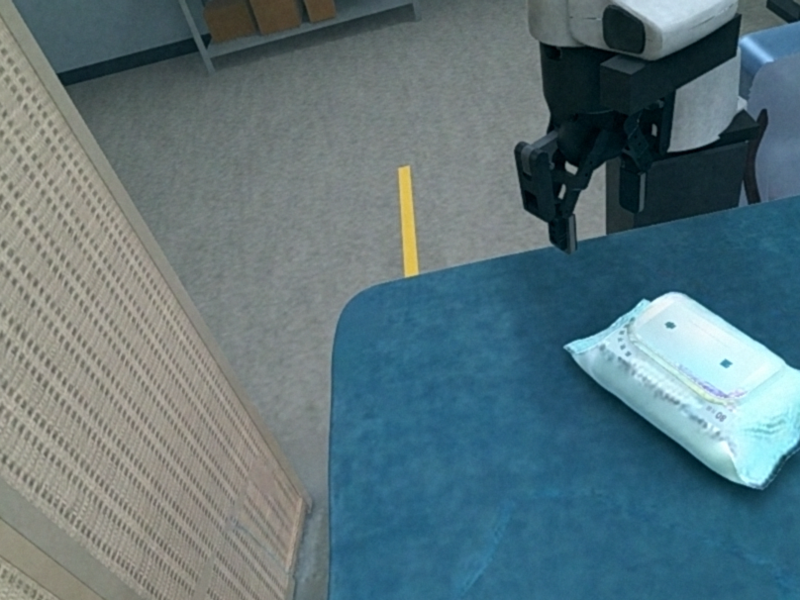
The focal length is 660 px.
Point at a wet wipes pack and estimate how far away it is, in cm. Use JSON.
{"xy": [755, 418], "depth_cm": 48.9}
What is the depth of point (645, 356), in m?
0.54
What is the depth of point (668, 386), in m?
0.52
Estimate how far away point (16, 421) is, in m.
0.70
